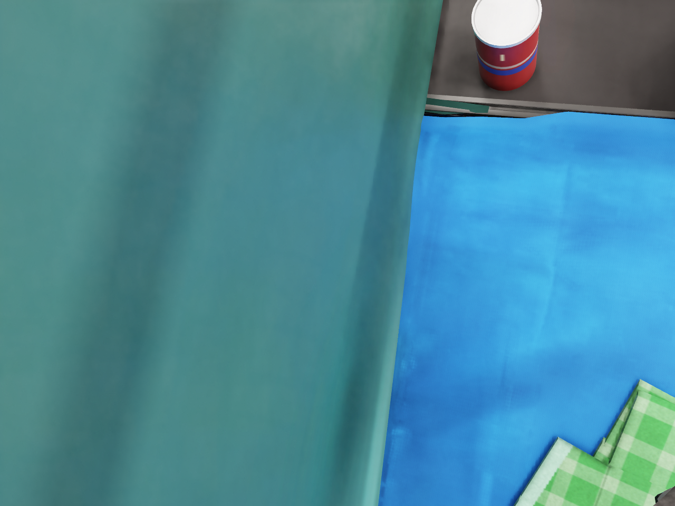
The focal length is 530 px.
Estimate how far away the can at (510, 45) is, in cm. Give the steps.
Actual size ≈ 6.4 cm
Edge pixels: (475, 45), (537, 45)
Size in the image = 537 - 475 = 62 px
Depth = focal length * actual size / size in the image = 530 * 6.4 / 62 = 54.7 cm
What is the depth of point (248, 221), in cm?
34.9
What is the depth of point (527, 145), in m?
0.59
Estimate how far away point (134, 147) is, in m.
0.24
